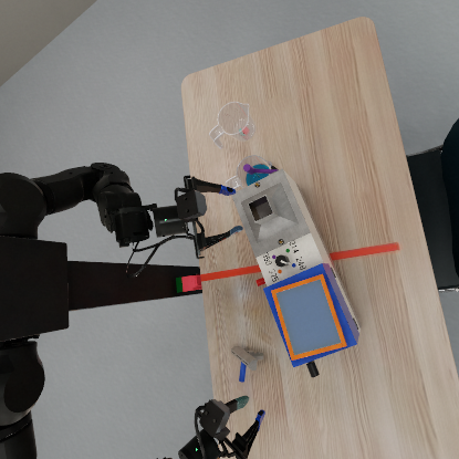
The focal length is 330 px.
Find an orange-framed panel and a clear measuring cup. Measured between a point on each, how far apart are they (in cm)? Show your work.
Orange-framed panel: at (316, 308), depth ≈ 64.2 cm
Clear measuring cup: at (243, 129), depth ≈ 88.0 cm
Offset in the image plane ≈ 44.4 cm
Depth offset = 88.0 - 64.2 = 23.8 cm
Straight-line distance = sqrt(offset in the image plane^2 + depth offset^2) = sqrt(44.4^2 + 23.8^2) = 50.4 cm
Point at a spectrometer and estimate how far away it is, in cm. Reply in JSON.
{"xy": [282, 261], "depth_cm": 68.6}
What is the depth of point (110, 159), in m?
2.039
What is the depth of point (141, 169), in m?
1.962
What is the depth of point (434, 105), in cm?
153.2
